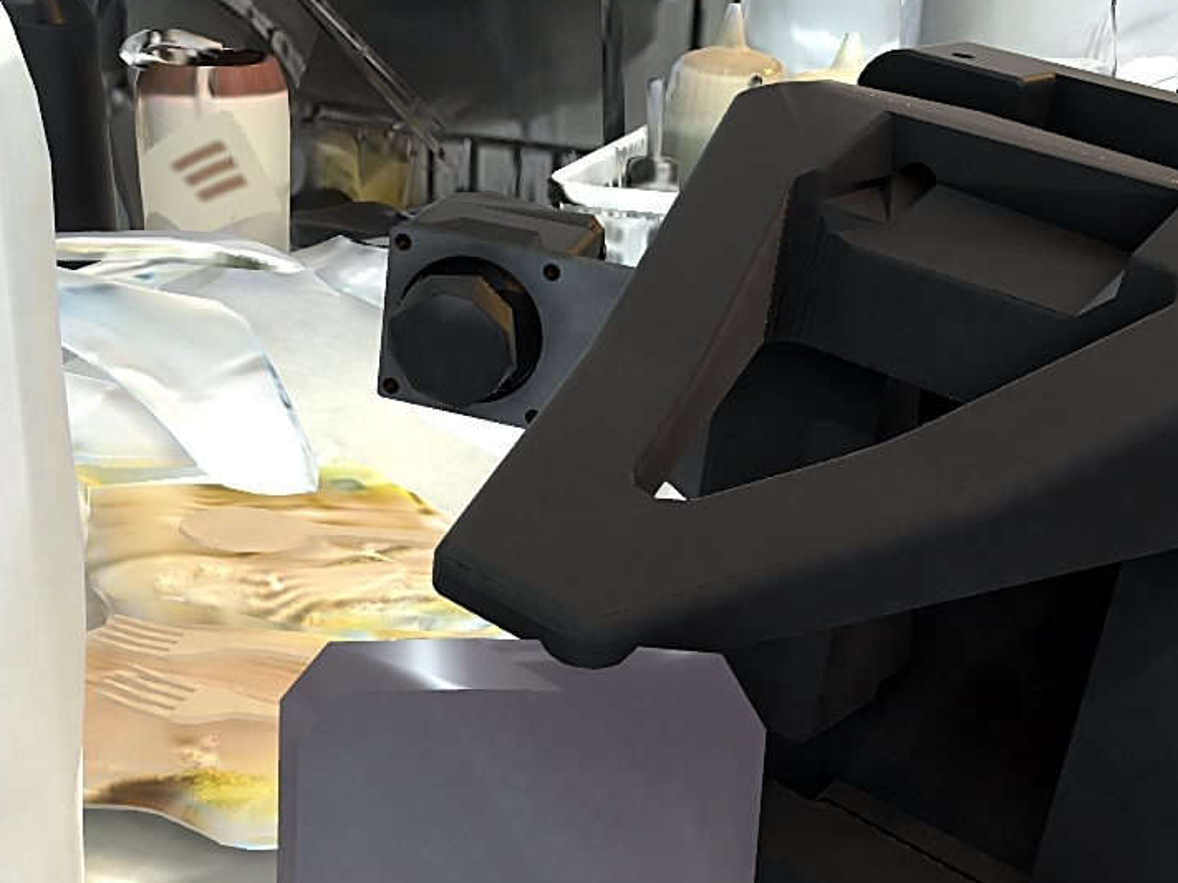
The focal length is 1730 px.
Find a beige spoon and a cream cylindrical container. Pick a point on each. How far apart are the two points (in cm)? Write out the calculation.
Beige spoon: pixel (259, 535), depth ≈ 59.9 cm
Cream cylindrical container: pixel (184, 130), depth ≈ 80.9 cm
Offset across the image ≈ 19.6 cm
Depth offset = 80.9 − 59.9 = 21.0 cm
Straight-line distance = √(offset across the image² + depth offset²) = √(19.6² + 21.0²) = 28.7 cm
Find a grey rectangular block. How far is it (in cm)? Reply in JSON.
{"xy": [512, 796], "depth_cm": 11.4}
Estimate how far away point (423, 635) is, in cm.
58.5
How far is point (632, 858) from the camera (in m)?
0.116
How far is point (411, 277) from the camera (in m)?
0.236
